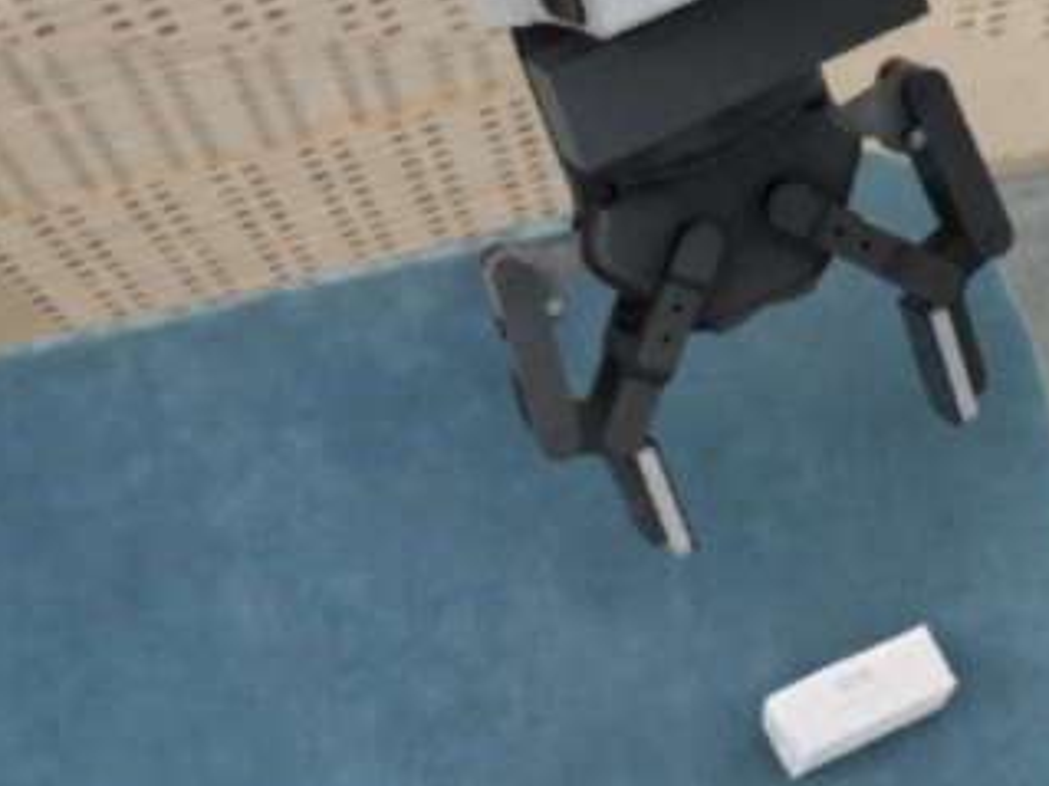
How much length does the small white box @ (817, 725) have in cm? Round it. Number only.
6
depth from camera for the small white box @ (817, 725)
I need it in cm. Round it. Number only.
70
